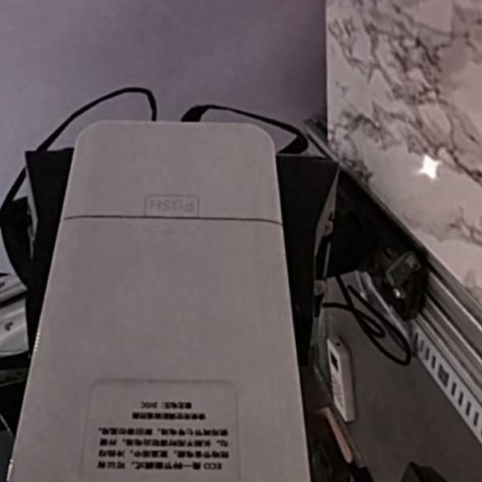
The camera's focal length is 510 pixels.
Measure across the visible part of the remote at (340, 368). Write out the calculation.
True span ≈ 14.0 cm
Endpoints: (337, 336), (347, 421)
Apparent span = √((347 − 337)² + (421 − 336)²) = 86 px
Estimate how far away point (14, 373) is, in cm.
47.3
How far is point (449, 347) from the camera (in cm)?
46.2
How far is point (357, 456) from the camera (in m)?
0.86
